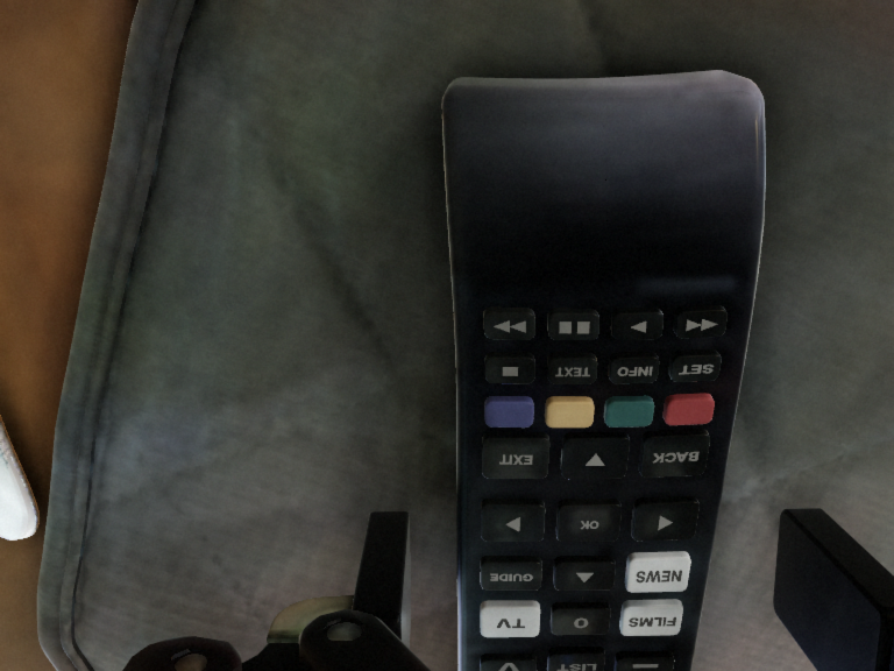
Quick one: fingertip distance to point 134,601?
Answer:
3.7 inches
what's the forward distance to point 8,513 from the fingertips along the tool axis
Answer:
0.5 inches
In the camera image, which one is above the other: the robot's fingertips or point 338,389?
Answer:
point 338,389
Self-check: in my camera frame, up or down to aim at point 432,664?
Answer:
down
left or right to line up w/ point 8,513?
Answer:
left
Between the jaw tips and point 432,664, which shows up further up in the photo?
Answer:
the jaw tips
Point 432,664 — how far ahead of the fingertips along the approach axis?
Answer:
0.5 inches
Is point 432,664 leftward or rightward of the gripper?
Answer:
left
